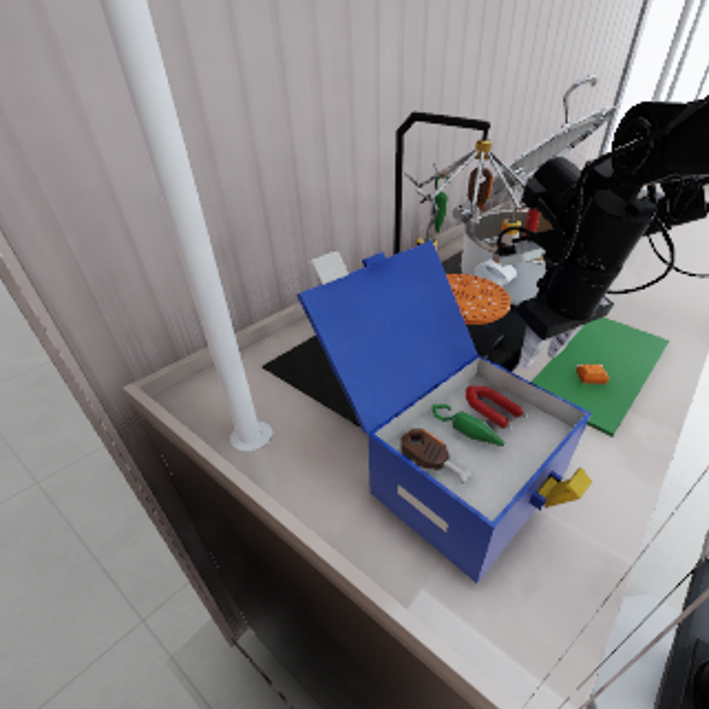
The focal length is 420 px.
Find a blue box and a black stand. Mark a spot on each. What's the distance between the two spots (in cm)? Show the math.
Blue box: at (416, 327), depth ≈ 51.7 cm
Black stand: at (487, 144), depth ≈ 57.2 cm
Gap in the image plane ≈ 27.3 cm
Depth gap = 57.2 − 51.7 = 5.5 cm
Straight-line distance = √(gap in the image plane² + depth gap²) = √(27.3² + 5.5²) = 27.8 cm
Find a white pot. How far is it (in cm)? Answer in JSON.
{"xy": [544, 153], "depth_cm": 94.7}
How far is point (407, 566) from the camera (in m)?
0.466
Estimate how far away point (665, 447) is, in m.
0.618
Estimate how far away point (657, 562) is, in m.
1.484
